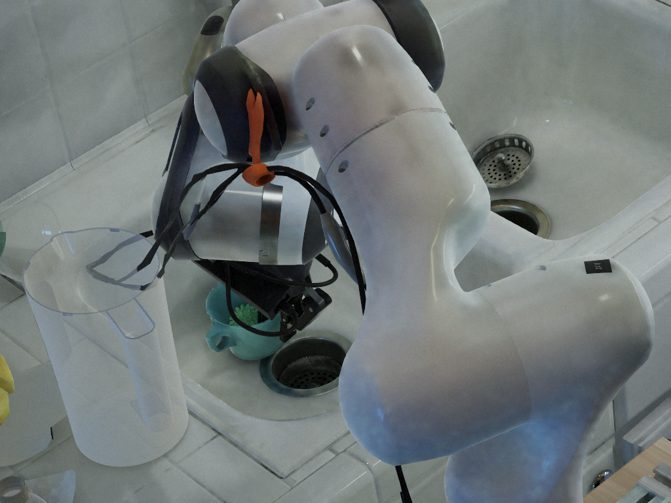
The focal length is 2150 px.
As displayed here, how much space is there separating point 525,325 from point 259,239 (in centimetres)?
60.7

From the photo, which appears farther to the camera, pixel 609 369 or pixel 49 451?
pixel 49 451

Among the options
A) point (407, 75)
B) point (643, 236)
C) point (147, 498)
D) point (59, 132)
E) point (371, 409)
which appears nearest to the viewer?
point (371, 409)

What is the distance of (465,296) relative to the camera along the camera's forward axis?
1.620m

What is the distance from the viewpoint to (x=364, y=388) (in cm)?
158.6

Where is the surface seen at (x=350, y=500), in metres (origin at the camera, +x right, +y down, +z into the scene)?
(0.015, 0.235, 2.036)

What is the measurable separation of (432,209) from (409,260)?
45mm

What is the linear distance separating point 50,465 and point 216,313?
44.7cm

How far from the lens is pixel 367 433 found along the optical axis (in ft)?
5.235

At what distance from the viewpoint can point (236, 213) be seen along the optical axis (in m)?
2.159

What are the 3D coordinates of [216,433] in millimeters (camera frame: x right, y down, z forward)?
(-117, 179, 2114)

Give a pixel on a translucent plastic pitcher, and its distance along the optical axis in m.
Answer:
[98,276], 2.092 m

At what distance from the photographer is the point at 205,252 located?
2.183 m

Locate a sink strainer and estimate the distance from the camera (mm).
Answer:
(508, 167), 2705 mm

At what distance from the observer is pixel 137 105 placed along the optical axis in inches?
99.19

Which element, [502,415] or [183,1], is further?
[183,1]

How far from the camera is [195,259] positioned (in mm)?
2198

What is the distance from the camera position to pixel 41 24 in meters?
2.374

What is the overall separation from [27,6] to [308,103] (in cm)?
73.1
